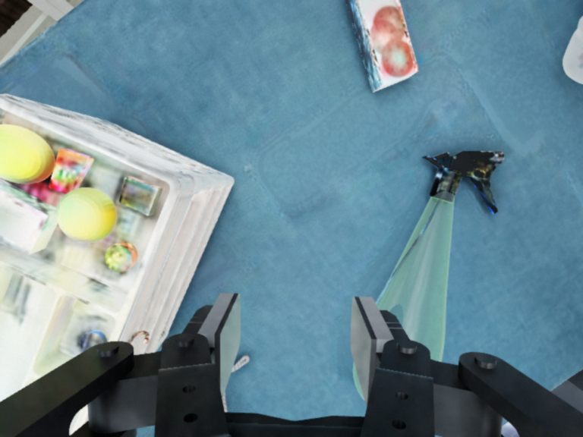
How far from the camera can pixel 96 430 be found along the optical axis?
0.104m

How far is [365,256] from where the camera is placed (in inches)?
19.62

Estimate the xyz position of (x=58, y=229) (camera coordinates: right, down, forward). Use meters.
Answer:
(-0.152, 0.007, 0.272)

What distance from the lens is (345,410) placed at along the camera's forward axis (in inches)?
20.50

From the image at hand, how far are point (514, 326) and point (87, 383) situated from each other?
0.539 metres

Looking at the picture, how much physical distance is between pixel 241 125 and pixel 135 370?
1.304 feet

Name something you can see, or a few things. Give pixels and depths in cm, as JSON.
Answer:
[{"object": "yellow lemon", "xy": [86, 215], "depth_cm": 24.0}]

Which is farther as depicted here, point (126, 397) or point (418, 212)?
point (418, 212)

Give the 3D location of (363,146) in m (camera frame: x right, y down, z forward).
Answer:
(0.083, -0.083, 0.483)

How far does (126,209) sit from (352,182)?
28.3 cm

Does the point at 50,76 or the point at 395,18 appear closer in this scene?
the point at 395,18

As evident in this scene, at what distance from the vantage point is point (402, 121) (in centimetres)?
48.1

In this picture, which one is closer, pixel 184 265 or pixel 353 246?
pixel 184 265

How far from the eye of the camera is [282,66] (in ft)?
1.541

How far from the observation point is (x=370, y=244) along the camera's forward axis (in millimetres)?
497

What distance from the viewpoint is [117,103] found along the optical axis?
469 millimetres

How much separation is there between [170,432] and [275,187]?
16.61 inches

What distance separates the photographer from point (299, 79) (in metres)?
0.472
